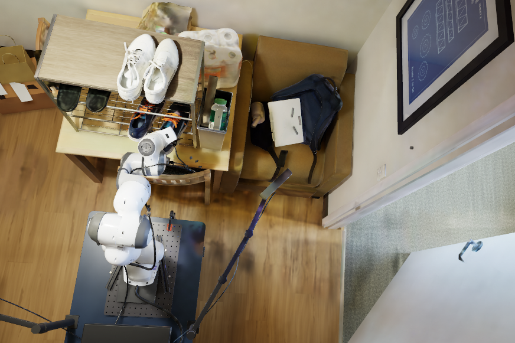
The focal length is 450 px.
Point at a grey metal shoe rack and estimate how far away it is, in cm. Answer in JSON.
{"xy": [93, 53], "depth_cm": 186.8}
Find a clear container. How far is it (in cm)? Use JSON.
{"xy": [219, 123], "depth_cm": 219.0}
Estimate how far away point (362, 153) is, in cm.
261.1
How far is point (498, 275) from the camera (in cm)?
209.1
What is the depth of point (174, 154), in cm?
245.6
